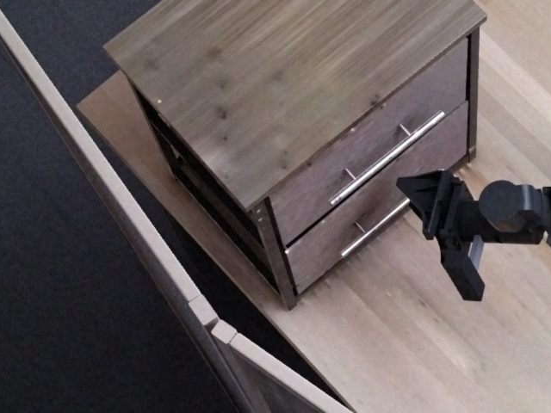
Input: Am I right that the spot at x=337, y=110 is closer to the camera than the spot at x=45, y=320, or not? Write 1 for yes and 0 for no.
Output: 1
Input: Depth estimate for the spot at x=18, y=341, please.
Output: Looks like 3.30 meters.
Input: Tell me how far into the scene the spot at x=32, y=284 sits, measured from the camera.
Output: 3.34 meters, roughly.
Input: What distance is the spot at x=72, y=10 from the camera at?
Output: Maybe 3.56 meters.
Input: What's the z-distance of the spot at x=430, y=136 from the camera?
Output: About 2.26 meters.
